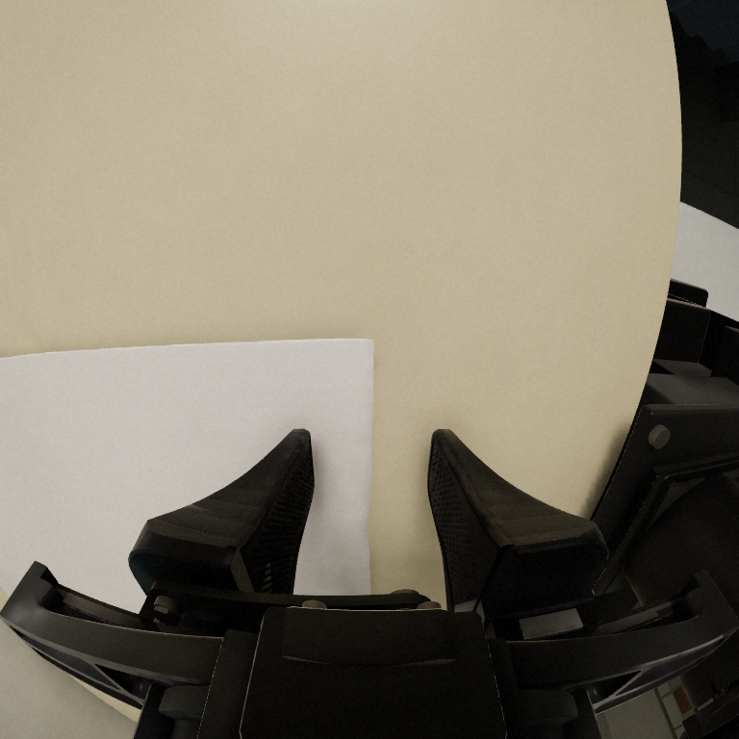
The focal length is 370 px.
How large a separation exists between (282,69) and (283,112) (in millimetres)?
16

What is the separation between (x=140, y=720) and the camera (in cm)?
2.6

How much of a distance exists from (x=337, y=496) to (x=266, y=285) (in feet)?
0.286

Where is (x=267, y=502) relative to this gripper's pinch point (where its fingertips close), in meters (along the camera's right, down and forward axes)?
(-0.023, 0.000, -0.050)

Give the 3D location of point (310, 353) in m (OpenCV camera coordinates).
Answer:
(-0.019, -0.005, 0.121)

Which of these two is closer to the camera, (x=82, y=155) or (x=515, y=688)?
(x=515, y=688)

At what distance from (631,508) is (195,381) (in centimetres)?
19.2

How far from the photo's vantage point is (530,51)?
82mm

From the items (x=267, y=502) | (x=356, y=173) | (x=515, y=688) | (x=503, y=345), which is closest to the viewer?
(x=515, y=688)

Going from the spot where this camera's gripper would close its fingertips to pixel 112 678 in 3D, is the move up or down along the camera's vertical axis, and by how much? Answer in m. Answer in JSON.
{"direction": "down", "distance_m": 0.026}

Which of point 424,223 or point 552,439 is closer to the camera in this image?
point 424,223

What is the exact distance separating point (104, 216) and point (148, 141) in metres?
0.032

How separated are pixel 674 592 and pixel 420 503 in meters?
0.117

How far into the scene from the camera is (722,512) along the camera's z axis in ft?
0.300

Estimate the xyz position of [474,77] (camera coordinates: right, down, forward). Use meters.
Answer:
(0.033, -0.092, 0.088)

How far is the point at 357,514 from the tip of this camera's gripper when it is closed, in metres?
0.042

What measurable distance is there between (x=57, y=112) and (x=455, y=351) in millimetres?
185

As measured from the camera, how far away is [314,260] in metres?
0.111

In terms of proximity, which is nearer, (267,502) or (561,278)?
(267,502)

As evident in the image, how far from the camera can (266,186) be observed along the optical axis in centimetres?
10.2

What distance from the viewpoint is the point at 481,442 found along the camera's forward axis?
138mm

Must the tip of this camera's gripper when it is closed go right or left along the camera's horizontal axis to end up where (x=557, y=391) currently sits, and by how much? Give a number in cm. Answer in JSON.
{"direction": "right", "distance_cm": 7.2}

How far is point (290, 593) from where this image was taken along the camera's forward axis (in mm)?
86

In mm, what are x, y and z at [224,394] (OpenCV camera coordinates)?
(-52, 9, 127)

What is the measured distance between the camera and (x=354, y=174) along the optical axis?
10.1 centimetres

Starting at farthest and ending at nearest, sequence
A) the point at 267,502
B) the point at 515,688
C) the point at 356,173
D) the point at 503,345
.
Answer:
1. the point at 503,345
2. the point at 356,173
3. the point at 267,502
4. the point at 515,688

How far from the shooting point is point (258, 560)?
0.062m
